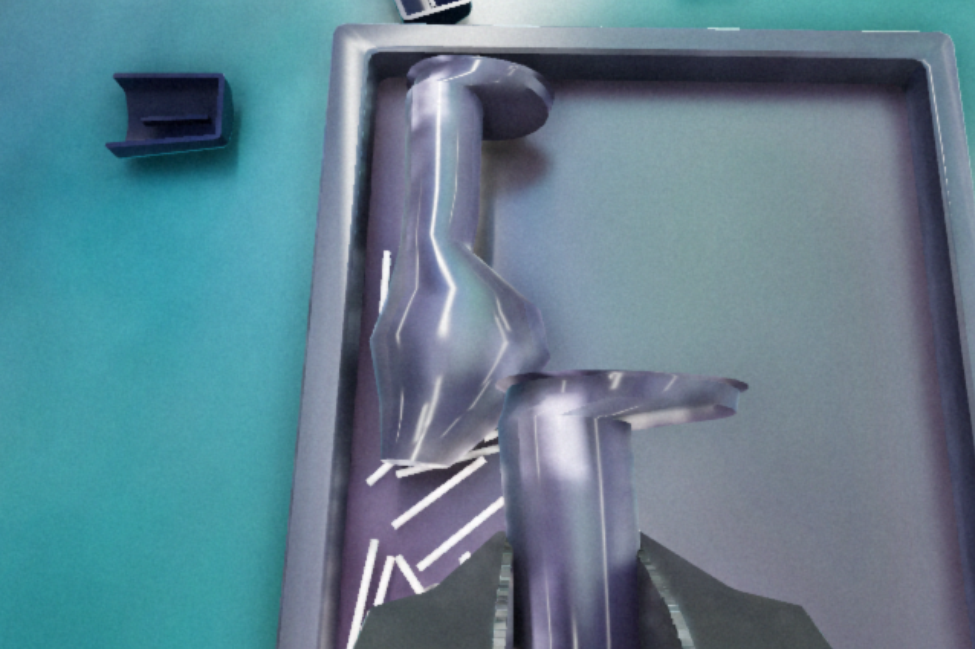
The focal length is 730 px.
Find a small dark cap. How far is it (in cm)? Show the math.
Position in the image: (167, 118)
Endpoints: (169, 73), (169, 153)
Size in pixels = 153 - 73 = 80 px
Actual size ~ 2.1 cm
Depth = focal length * actual size / size in pixels = 730 * 2.1 / 80 = 19.2 cm
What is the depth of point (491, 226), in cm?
18.0
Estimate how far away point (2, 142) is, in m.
0.188
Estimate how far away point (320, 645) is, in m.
0.146
